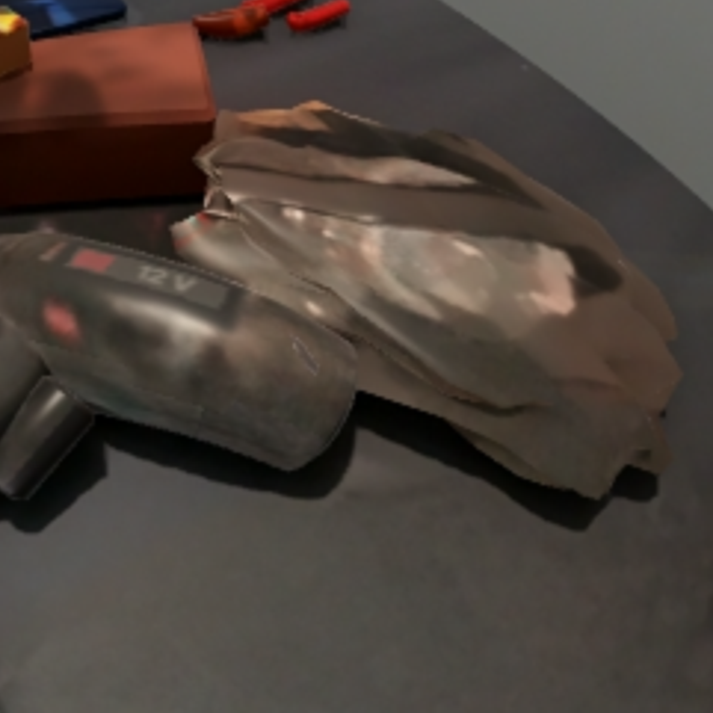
How much is the distance from the reddish-brown box seen at (90, 99) to the crumpled wrapping seen at (347, 196)?
They're about 117 mm apart.
how far is it the spot at pixel (28, 10) to the spot at pixel (460, 158)
roughly 280 mm
how far between the spot at pixel (205, 31) and the spot at pixel (93, 181)
It comes to 153 mm.
distance camera the reddish-brown box seen at (90, 99)
I'd say 242 mm.
what depth is the crumpled wrapping seen at (347, 196) at
I'd estimate 261 mm.
Estimate how far from the lens the spot at pixel (28, 10) is.
The camera is 328 mm from the spot at pixel (28, 10).
How much distance separates the camera from the spot at pixel (93, 181)?
265 mm or so.
what's the real distance the spot at pixel (634, 326) to the spot at pixel (318, 344)
About 151 mm apart.
